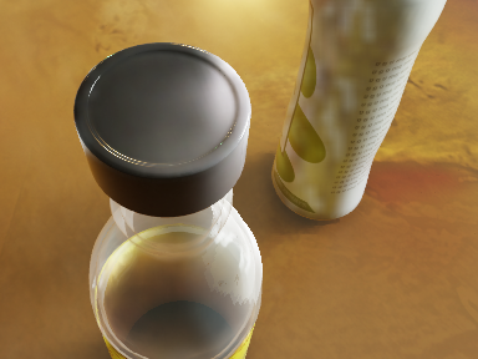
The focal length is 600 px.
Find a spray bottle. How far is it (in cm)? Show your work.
Position in the image: (331, 156)
Endpoints: (297, 75), (394, 116)
Apparent size = sqrt((394 - 297)^2 + (116 - 75)^2) = 105 px
Real size: about 4.8 cm
Depth = focal length * real size / apparent size = 600 * 4.8 / 105 = 27.4 cm
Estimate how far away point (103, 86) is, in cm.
12.3
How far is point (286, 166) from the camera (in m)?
0.313
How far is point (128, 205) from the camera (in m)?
0.124
